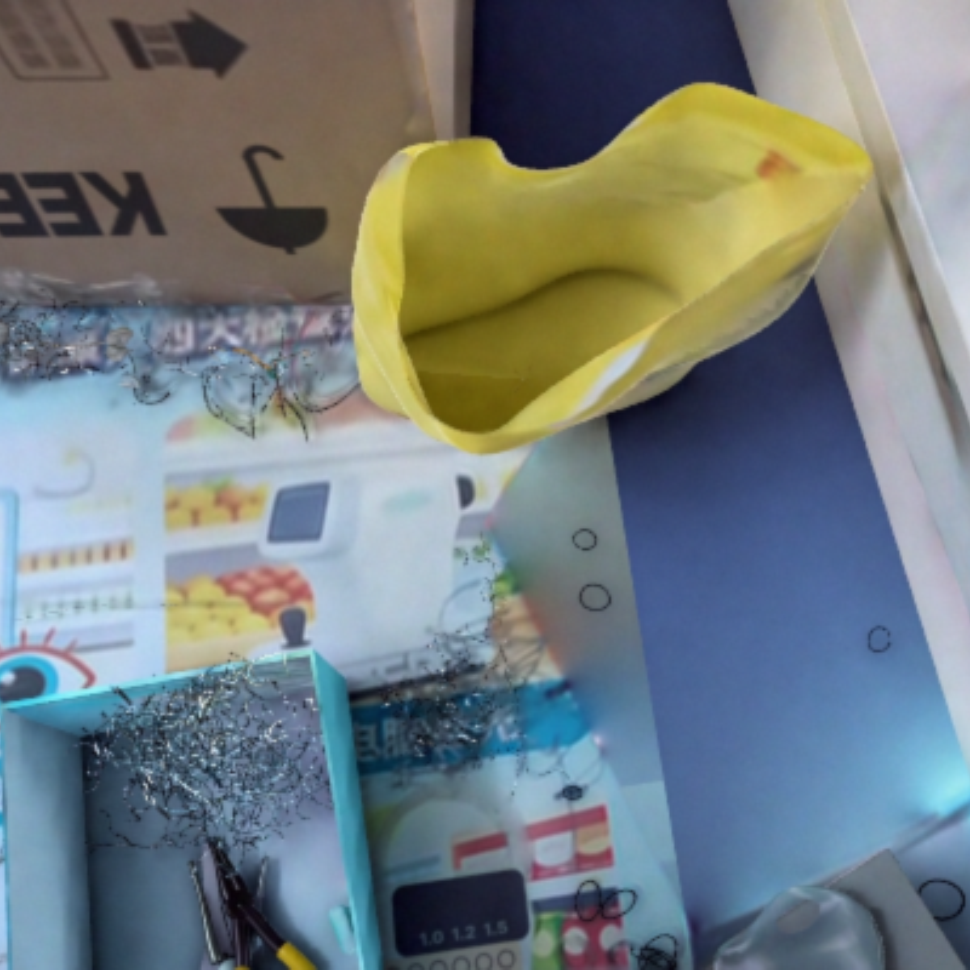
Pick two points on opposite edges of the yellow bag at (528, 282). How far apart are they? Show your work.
Actual size ≈ 26.6 cm
Endpoints: (354, 321), (848, 212)
Apparent size = √((848 - 354)² + (321 - 212)²) = 506 px
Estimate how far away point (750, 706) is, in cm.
71.1
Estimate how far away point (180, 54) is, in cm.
58.5
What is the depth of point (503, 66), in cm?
87.8
